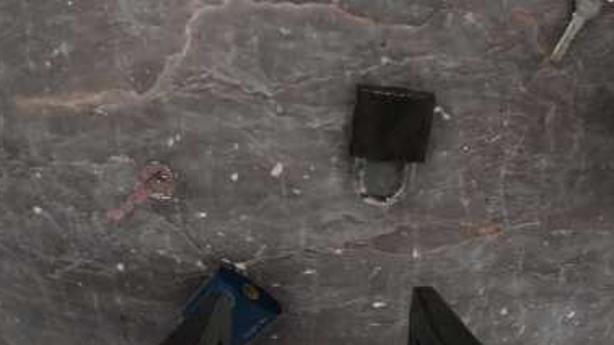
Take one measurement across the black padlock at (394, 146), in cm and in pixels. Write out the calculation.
Actual size ≈ 3.1 cm
Opposite edges: (350, 141), (426, 151)
Size in the image = √((426 − 350)² + (151 − 141)²) = 77 px
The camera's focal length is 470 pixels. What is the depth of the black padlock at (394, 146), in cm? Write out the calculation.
Distance = focal length × actual size / size in the image = 470 × 3.1 / 77 = 18.9 cm
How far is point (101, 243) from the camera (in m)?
0.210
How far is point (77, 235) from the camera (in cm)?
20.9
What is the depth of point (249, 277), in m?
0.215
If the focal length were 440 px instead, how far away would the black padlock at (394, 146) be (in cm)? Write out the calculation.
Distance = focal length × actual size / size in the image = 440 × 3.1 / 77 = 17.7 cm
